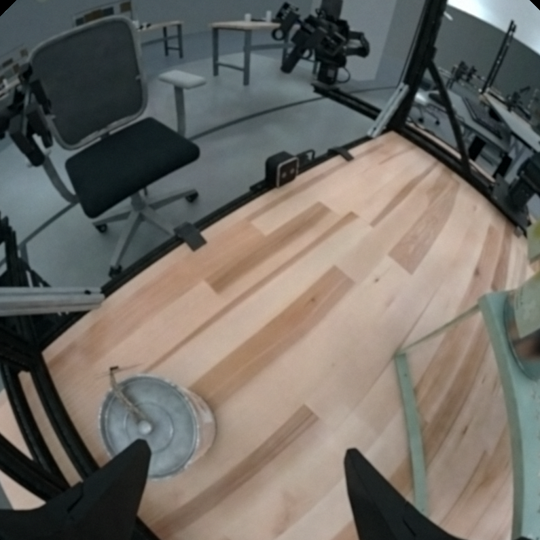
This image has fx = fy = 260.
[INFO] offset from gripper axis to the surface at (x=177, y=471) (centimeters; use signs: + is right and down): [-5, 6]
[INFO] measured depth of the surface at (x=177, y=471) (centimeters): 13
[INFO] jaws-to-surface at (x=121, y=445) translation (centimeters; use signs: + is right and down and forward): [-9, 5, 3]
